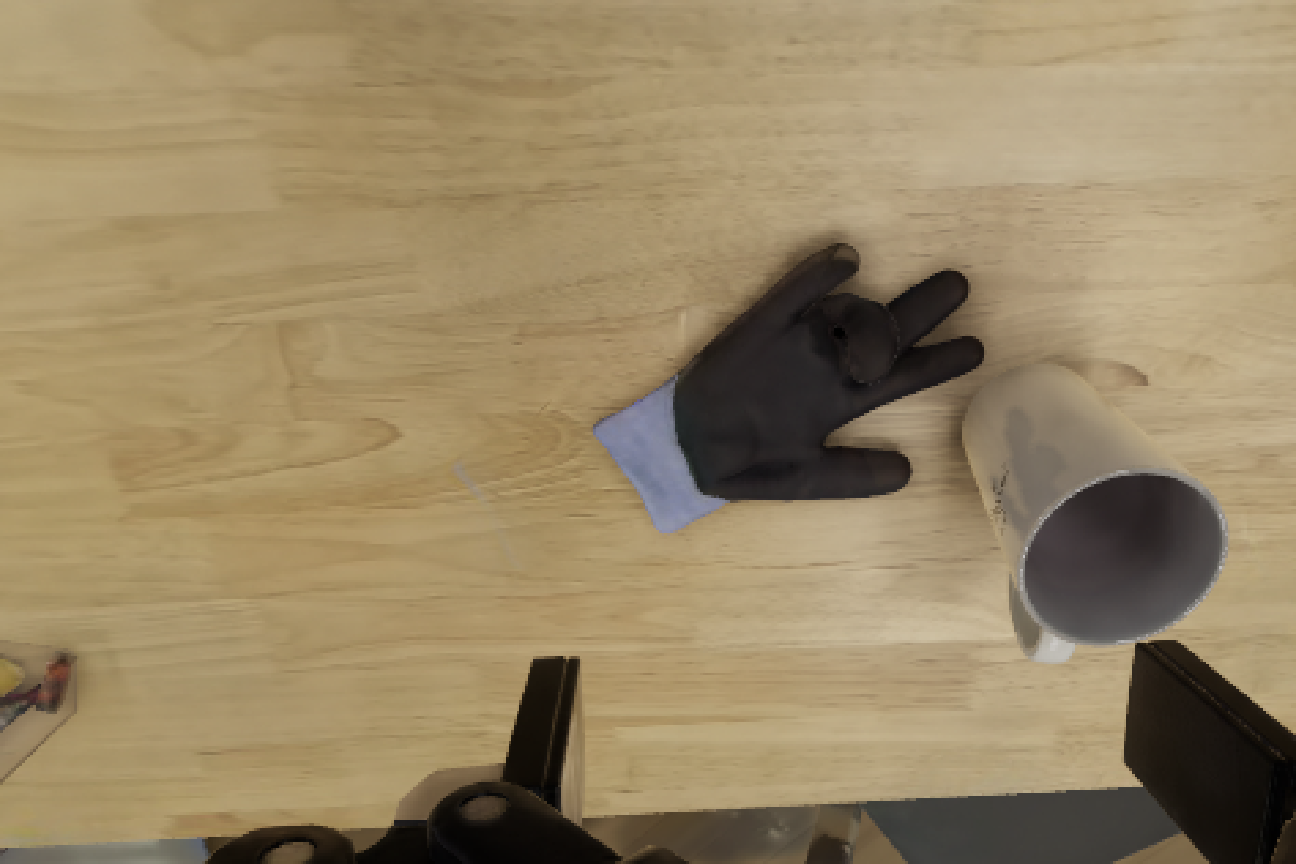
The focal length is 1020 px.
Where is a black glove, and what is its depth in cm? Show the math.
Position in the image: (739, 395)
Edge pixels: (656, 528), (967, 283)
Apparent span = √((967 - 656)² + (528 - 283)²) = 396 px
True span ≈ 19.6 cm
Distance from the camera = focal length × true span / apparent span = 1020 × 19.6 / 396 = 50.5 cm
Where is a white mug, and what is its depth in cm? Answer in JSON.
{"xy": [1111, 553], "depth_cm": 46.4}
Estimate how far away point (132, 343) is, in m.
0.477
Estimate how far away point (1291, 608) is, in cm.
57.9
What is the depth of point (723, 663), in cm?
57.8
